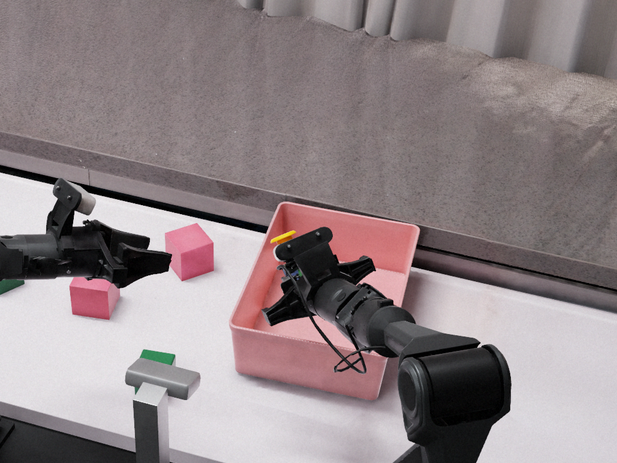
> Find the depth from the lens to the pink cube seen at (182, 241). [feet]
5.8
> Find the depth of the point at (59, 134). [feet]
6.3
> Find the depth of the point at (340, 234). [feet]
5.9
